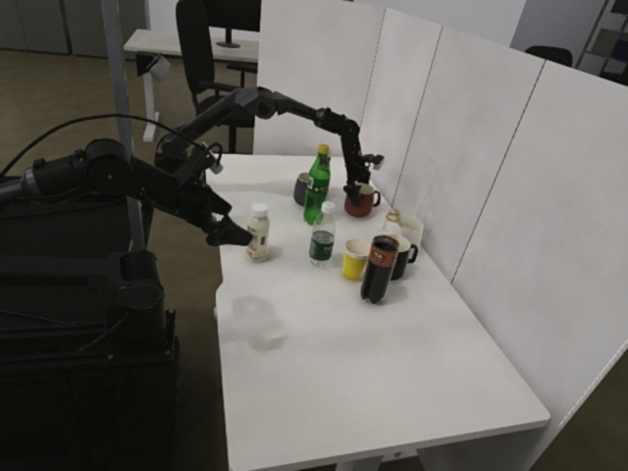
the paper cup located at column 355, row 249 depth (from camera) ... 1065 millimetres
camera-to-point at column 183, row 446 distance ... 1396 millimetres
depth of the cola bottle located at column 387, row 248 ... 892 millimetres
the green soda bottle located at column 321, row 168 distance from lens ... 1144 millimetres
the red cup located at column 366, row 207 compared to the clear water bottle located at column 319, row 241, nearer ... The clear water bottle
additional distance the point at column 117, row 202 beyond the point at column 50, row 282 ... 571 millimetres
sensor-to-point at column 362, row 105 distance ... 1617 millimetres
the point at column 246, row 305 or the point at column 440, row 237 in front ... The point at column 246, row 305
